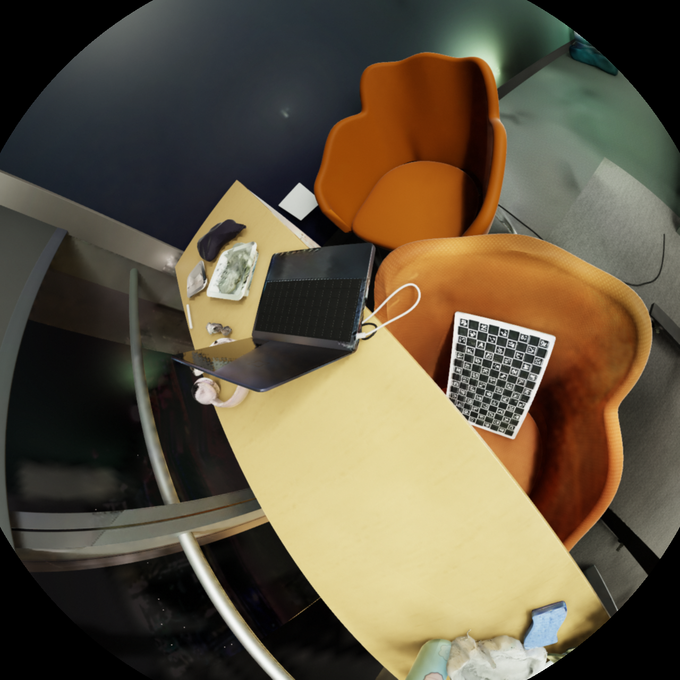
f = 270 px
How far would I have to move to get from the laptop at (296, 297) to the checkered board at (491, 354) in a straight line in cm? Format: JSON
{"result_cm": 40.9}
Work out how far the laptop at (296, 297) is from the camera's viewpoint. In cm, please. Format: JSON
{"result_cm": 54.0}
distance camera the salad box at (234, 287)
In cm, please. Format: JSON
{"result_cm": 65.4}
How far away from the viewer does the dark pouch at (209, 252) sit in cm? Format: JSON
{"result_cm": 74.3}
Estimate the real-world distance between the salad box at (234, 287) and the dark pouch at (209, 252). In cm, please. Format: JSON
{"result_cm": 21.3}
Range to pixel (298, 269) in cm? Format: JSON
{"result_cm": 55.4}
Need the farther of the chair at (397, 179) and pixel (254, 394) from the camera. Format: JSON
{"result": "chair at (397, 179)"}
